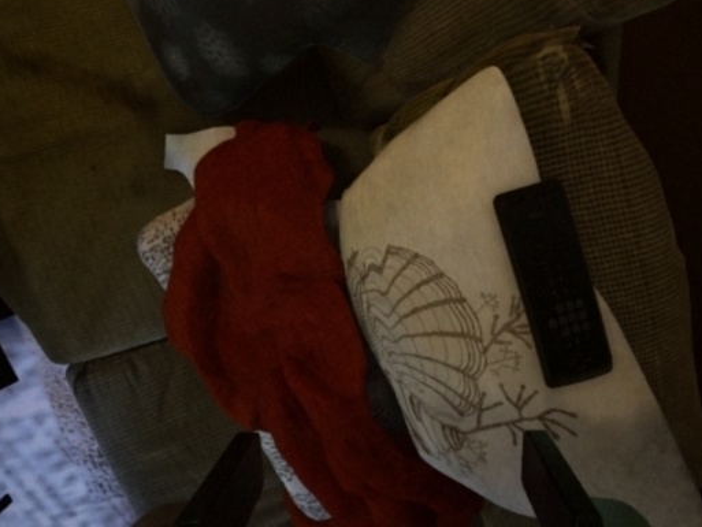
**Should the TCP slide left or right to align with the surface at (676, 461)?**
right

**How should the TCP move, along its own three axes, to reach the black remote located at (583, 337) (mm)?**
right by 144 mm; down by 16 mm; forward by 146 mm

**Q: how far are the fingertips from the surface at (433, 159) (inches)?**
9.1 in

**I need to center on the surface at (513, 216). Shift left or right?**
right

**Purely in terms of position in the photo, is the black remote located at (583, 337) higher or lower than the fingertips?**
higher

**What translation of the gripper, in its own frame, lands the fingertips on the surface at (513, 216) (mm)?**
right by 89 mm; up by 74 mm; forward by 154 mm

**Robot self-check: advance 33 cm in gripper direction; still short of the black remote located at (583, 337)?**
no

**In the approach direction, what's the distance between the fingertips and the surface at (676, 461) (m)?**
0.134 m

